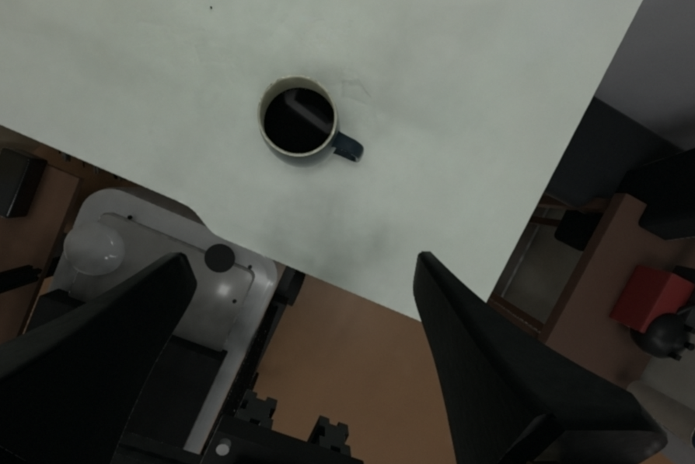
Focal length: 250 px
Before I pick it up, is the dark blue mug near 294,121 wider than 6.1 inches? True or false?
false
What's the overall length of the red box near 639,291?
5.5 inches
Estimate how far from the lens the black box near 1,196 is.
20.1 inches
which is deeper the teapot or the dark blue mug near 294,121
the teapot
